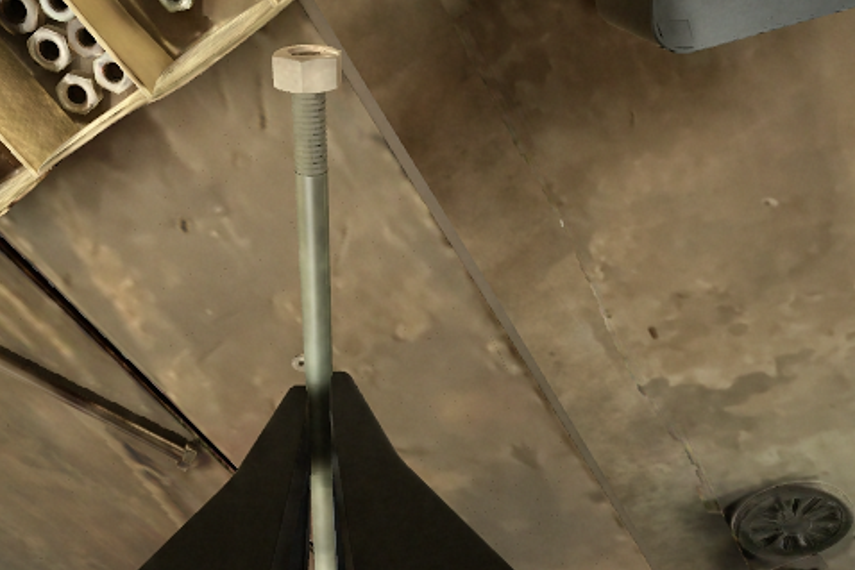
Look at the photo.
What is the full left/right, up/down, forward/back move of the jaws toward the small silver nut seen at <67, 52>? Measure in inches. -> left by 3.2; up by 1.4; forward by 4.8
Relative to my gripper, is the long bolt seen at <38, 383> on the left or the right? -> left
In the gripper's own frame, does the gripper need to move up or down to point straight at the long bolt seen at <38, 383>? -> down
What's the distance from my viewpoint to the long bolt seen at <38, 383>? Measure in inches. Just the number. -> 10.8
